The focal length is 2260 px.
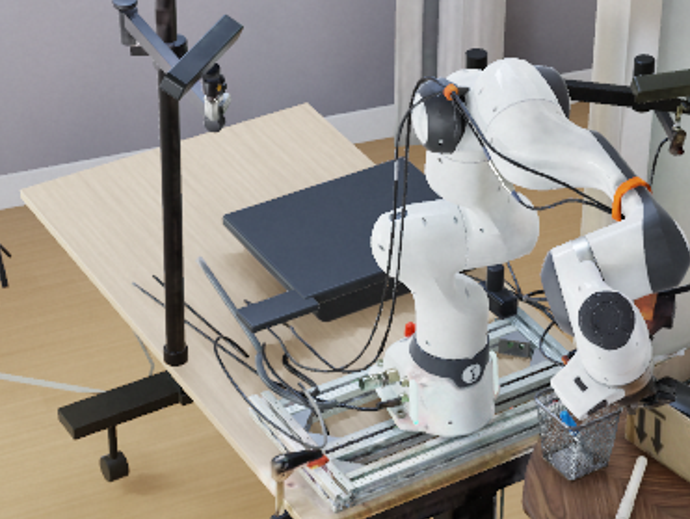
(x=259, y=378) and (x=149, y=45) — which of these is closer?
(x=149, y=45)

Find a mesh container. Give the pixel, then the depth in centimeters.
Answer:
(575, 460), 314.2 centimeters

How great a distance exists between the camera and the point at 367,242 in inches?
152.26

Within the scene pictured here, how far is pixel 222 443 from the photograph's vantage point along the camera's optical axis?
4.763 metres

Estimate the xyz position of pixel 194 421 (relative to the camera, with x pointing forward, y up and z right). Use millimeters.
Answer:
(4825, -345, -321)

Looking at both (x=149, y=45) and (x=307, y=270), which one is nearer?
(x=149, y=45)

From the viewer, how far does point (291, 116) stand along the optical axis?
171.56 inches

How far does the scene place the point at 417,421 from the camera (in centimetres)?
351.3

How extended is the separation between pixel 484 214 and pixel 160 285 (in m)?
0.819

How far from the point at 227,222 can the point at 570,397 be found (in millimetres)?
1226

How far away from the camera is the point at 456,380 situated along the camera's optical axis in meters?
3.459

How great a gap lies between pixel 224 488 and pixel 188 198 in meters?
0.780

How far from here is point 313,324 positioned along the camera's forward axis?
3.816 m

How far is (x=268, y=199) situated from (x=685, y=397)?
45.72 inches

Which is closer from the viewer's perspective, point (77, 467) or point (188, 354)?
point (188, 354)

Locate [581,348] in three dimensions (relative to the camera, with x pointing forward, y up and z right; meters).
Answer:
(2.723, -0.108, 0.285)

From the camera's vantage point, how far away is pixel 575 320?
2.698 m

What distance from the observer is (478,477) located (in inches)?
140.02
